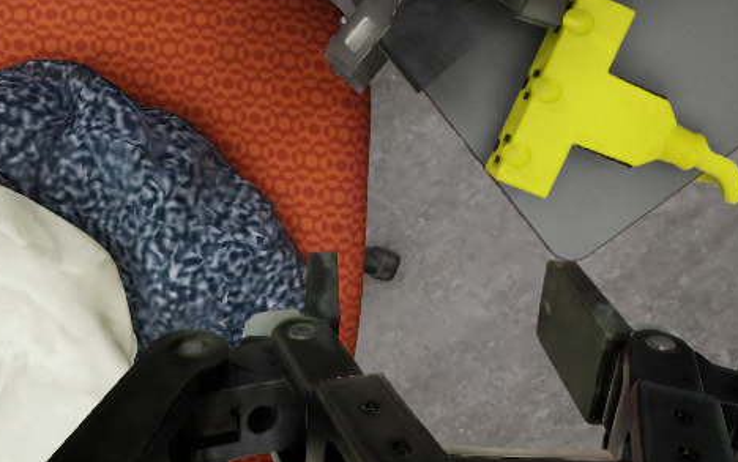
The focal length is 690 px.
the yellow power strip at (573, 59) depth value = 37 cm
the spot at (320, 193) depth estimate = 65 cm
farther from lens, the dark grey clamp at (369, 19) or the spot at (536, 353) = the spot at (536, 353)
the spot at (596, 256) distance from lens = 118 cm
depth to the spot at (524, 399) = 123 cm
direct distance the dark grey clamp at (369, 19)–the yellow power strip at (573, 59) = 11 cm
